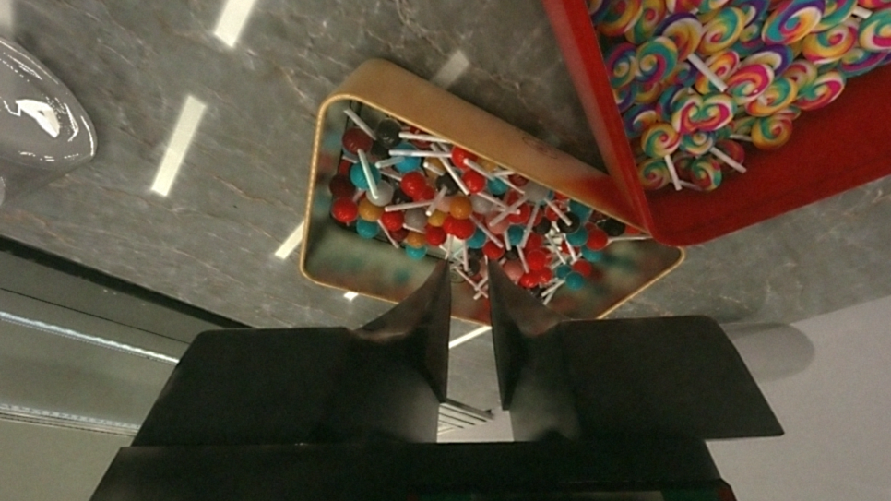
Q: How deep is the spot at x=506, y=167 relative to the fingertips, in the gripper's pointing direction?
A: 1.5 centimetres
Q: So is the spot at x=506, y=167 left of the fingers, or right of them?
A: Right
